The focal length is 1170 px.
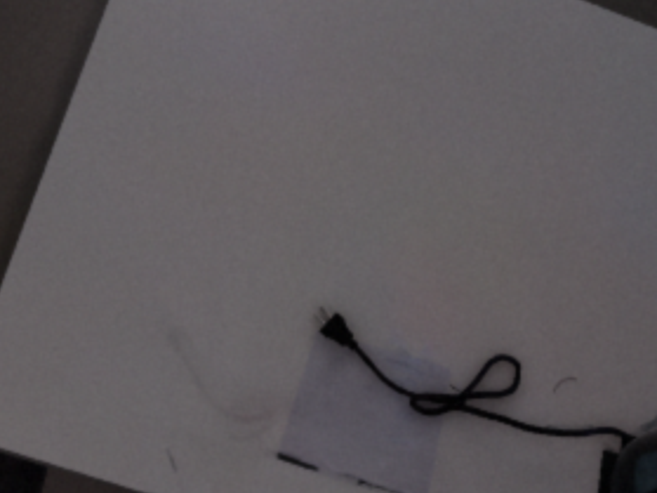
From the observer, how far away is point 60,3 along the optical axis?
2.17m

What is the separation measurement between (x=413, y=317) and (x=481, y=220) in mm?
158

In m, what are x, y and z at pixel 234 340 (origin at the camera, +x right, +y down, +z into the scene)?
(-0.104, 0.103, 1.295)

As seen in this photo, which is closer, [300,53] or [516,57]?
[300,53]

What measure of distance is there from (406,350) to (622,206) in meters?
0.36

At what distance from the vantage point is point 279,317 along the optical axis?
4.329 feet

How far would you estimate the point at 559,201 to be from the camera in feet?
4.86

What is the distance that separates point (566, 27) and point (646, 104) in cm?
14.7

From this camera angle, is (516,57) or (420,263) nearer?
(420,263)

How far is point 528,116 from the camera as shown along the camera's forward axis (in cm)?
150.5

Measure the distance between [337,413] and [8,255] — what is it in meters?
0.91

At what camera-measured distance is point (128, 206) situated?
1.30m

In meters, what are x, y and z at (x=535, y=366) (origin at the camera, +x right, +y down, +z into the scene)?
(0.242, 0.139, 1.402)

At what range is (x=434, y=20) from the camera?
150.4cm

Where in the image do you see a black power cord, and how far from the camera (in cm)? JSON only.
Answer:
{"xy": [342, 333], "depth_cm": 132.1}

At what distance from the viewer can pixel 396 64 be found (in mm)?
1466

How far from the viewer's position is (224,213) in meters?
1.33
